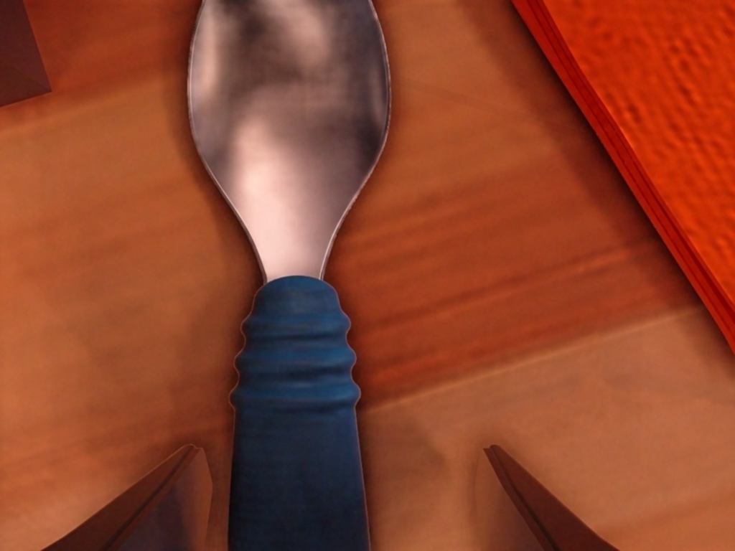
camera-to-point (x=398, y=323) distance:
0.134 metres
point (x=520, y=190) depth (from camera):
0.134 metres
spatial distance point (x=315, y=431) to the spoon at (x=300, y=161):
0.042 metres
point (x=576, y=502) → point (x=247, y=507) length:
0.054 metres
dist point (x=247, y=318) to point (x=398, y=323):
0.025 metres
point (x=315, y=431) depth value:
0.119 metres
